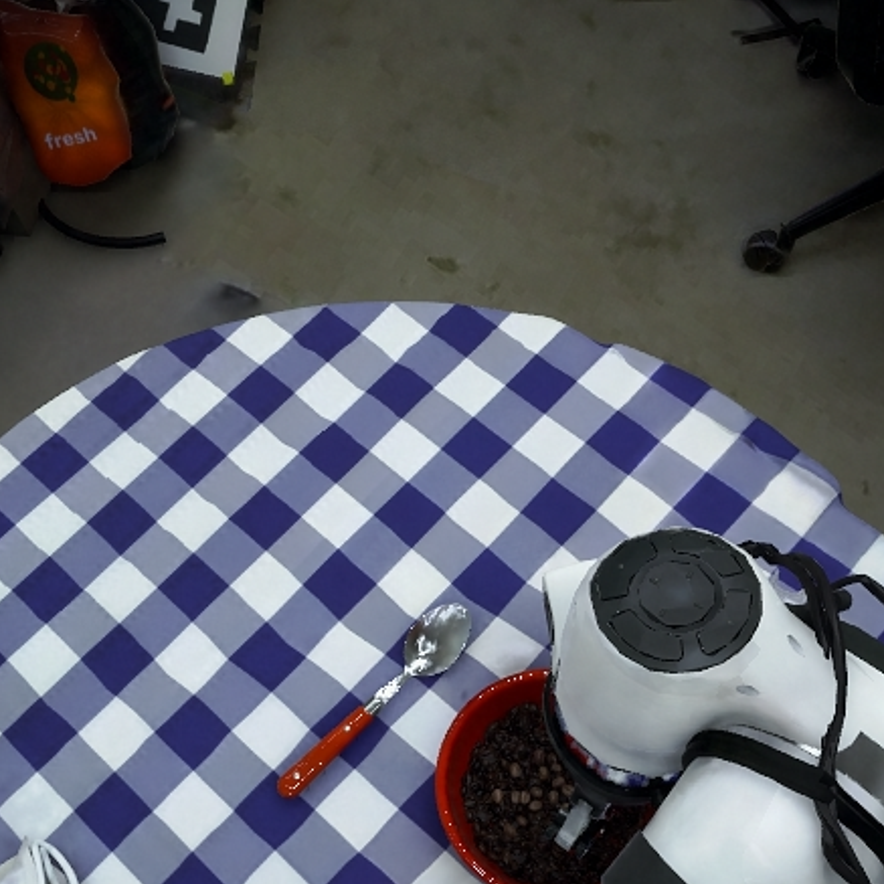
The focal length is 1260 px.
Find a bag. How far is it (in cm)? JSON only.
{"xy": [114, 120], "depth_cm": 201.9}
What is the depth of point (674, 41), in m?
2.19
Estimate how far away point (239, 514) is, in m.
1.03
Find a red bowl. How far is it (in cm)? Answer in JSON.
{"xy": [462, 729], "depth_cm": 87.5}
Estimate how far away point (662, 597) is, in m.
0.53
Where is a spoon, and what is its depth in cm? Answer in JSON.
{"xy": [448, 634], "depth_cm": 95.4}
